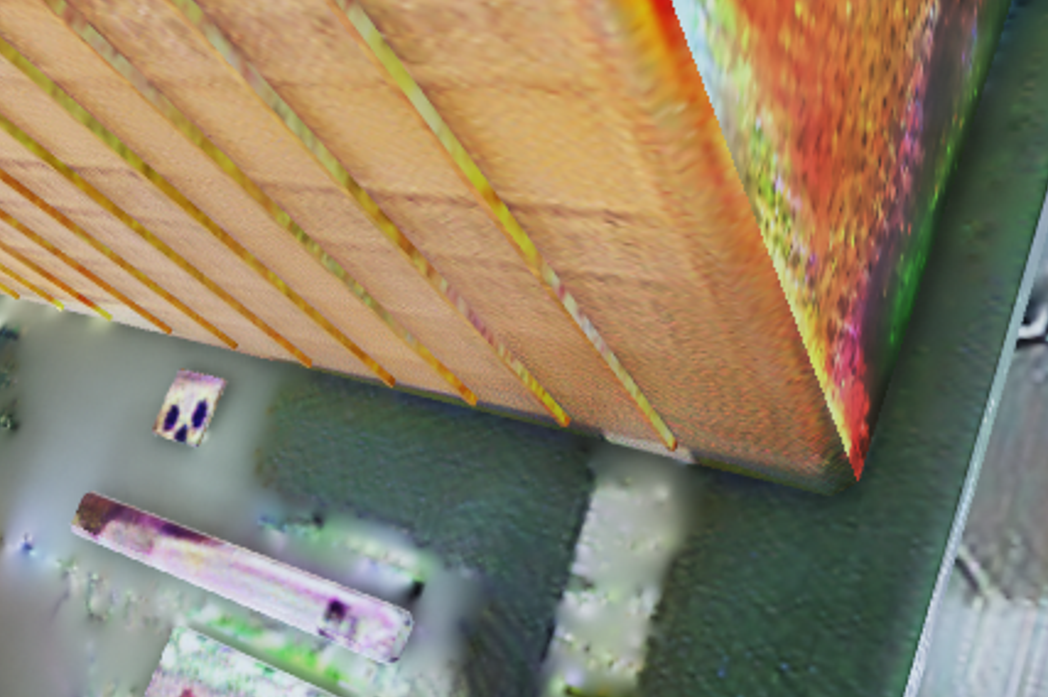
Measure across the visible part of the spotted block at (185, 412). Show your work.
Real size ~ 4.0 cm
Edge pixels: (174, 439), (203, 374)
Size in the image = sqrt((203 - 174)**2 + (439 - 374)**2) = 71 px
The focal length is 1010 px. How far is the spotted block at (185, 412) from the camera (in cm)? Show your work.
Depth = focal length * real size / size in the image = 1010 * 4.0 / 71 = 56.9 cm
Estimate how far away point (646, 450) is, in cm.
43.1
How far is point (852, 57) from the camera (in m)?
0.277
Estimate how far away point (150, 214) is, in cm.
40.3
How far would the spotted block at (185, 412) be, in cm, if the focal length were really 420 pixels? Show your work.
Depth = focal length * real size / size in the image = 420 * 4.0 / 71 = 23.7 cm
